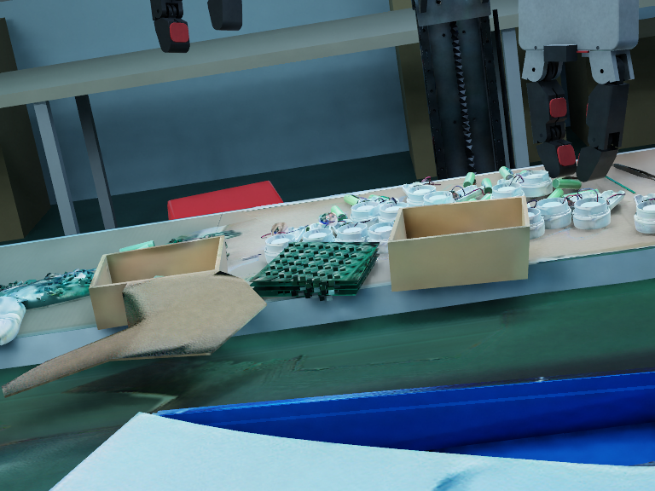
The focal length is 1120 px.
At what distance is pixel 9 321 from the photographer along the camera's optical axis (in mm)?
1397

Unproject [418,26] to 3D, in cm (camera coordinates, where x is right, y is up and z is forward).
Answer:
(17.8, 42.8, 219.4)

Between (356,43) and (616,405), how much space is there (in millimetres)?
2680

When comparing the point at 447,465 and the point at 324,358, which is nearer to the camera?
the point at 447,465

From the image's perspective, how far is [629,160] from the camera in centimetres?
171.4

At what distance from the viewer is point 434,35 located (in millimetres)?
2225

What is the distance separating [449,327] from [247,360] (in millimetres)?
238

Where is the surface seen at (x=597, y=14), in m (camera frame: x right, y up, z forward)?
(0.362, 0.311, 1.505)

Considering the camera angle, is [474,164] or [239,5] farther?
[474,164]

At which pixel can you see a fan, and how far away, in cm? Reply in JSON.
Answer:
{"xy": [602, 205], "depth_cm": 143.2}

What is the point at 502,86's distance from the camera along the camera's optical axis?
7.539 ft

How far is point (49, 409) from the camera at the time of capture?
1.26 meters

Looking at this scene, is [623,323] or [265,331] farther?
[265,331]

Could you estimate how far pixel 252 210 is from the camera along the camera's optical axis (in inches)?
70.06

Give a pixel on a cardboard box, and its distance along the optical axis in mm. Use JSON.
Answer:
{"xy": [205, 294], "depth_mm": 1318}

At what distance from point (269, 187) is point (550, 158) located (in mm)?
1270

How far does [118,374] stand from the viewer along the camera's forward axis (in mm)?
1327

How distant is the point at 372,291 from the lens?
136.4 centimetres

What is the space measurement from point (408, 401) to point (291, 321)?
0.46 m
